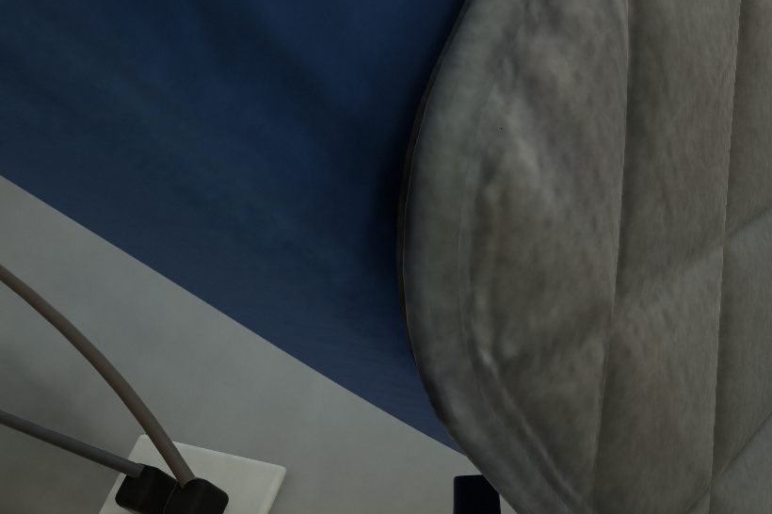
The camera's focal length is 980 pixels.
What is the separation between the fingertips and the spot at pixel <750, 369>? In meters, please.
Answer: 0.057m
